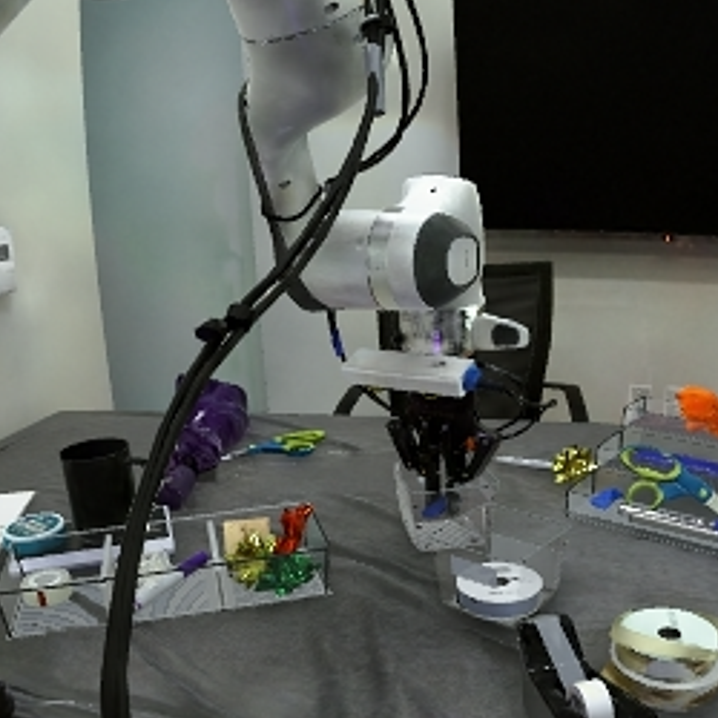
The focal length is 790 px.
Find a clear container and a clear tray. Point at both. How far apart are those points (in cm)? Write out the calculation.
Clear container: at (481, 575), depth ≈ 69.1 cm
Clear tray: at (636, 426), depth ≈ 100.4 cm
Offset across the image ≈ 28.8 cm
Depth offset = 100.4 - 69.1 = 31.3 cm
Distance = sqrt(offset across the image^2 + depth offset^2) = sqrt(28.8^2 + 31.3^2) = 42.5 cm
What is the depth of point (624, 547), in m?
0.851
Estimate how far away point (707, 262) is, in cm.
222.4
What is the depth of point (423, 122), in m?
2.290
